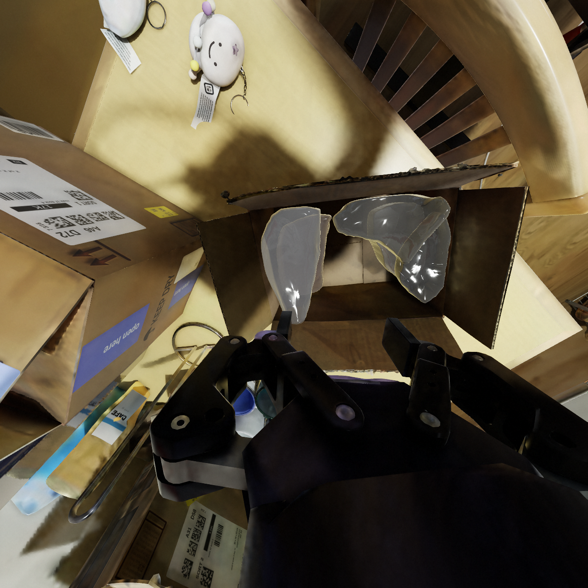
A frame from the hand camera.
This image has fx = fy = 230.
### What's the z-distance of the white plush toy near (217, 53) from the camera?
[a] 0.14 m
[b] 0.29 m
b

### Is pixel (198, 487) more in the foreground than the metal paper towel holder near (77, 519)?
[a] No
[b] Yes
b

### For this image, determine the depth of the translucent grey plastic packaging near (424, 234).
[a] 0.38 m
[b] 0.25 m
b

